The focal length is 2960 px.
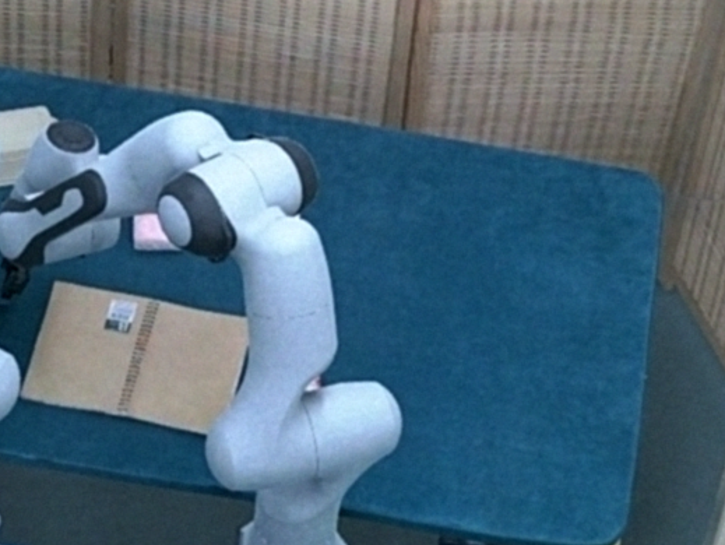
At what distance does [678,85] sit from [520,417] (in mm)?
916

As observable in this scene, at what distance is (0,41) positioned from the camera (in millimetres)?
4944

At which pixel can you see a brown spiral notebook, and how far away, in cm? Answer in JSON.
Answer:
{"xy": [190, 384], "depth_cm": 425.8}

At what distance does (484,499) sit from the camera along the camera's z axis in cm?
417.9

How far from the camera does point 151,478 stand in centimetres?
416.7

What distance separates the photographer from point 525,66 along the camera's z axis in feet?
16.064

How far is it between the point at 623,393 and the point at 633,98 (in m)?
0.819

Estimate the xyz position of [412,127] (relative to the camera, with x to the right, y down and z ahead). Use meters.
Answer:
(0.085, -0.244, 4.998)

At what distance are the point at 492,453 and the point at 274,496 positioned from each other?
0.463m

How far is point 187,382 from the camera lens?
4.261 metres

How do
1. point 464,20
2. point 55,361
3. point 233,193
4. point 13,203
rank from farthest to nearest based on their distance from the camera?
1. point 464,20
2. point 55,361
3. point 13,203
4. point 233,193

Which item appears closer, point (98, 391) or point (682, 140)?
point (98, 391)

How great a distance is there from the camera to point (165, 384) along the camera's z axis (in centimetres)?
425.3

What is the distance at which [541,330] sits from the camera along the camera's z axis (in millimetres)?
4371

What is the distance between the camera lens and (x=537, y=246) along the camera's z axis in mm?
4469

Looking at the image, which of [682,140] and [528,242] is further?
[682,140]

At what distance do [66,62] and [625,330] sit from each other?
1158mm

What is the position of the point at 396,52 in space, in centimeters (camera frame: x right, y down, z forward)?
(5.5, -36.1, 485.5)
